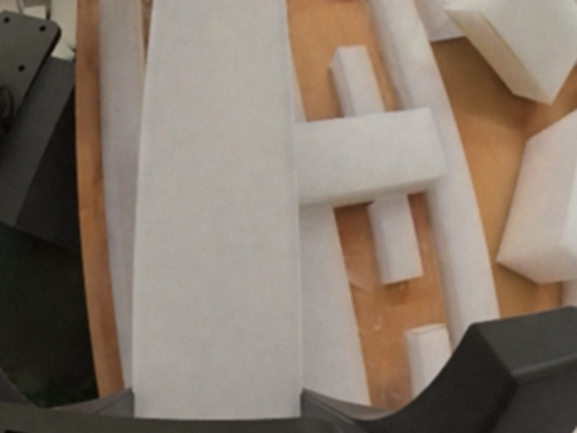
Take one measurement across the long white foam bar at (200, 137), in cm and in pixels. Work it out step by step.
Actual size ~ 5.0 cm
Opposite edges: (140, 137), (294, 137)
Size in the image = 294 - 140 = 154 px
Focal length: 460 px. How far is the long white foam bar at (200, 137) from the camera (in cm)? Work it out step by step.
Distance from the camera = focal length * actual size / size in the image = 460 * 5.0 / 154 = 14.9 cm
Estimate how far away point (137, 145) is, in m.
0.306
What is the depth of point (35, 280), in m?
0.902
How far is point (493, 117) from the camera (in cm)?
35.2
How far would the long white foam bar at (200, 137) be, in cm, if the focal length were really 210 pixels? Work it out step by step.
Distance from the camera = focal length * actual size / size in the image = 210 * 5.0 / 154 = 6.8 cm
